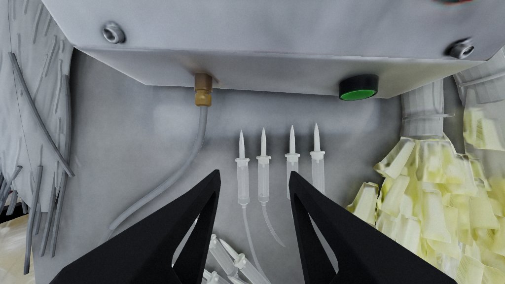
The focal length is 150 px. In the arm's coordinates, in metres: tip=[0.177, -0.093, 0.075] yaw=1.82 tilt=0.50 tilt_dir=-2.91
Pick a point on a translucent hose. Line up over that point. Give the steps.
Translucent hose: pixel (167, 182)
Where the gripper would land: (254, 162)
Offset right in the picture ≈ -0.083 m
Offset up in the picture ≈ -0.017 m
Picture right, in the arm's axes = (cos(yaw), sin(yaw)) = (cos(1.82), sin(1.82)) = (-0.247, 0.969)
Picture up, in the arm's axes = (-sin(yaw), cos(yaw)) = (-0.969, -0.247)
Move = offset right · picture right + offset up · picture up = -0.083 · (-0.247, 0.969) + (-0.017) · (-0.969, -0.247) = (0.037, -0.076) m
Target = tip + move = (0.177, -0.093) + (0.037, -0.076) = (0.214, -0.169) m
Distance to move = √(0.037² + (-0.076)²) = 0.085 m
Lined up to begin with (within 0.02 m)? 0.085 ≥ 0.02, so no
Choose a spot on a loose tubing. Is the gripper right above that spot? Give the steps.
Loose tubing: pixel (33, 72)
Where the gripper would land: (254, 162)
Offset right in the picture ≈ -0.219 m
Offset up in the picture ≈ 0.088 m
Picture right, in the arm's axes = (cos(yaw), sin(yaw)) = (cos(1.82), sin(1.82)) = (-0.247, 0.969)
Picture up, in the arm's axes = (-sin(yaw), cos(yaw)) = (-0.969, -0.247)
Move = offset right · picture right + offset up · picture up = -0.219 · (-0.247, 0.969) + 0.088 · (-0.969, -0.247) = (-0.031, -0.234) m
Target = tip + move = (0.177, -0.093) + (-0.031, -0.234) = (0.146, -0.327) m
Distance to move = √((-0.031)² + (-0.234)²) = 0.236 m
Lined up (within 0.02 m)? 0.236 ≥ 0.02, so no
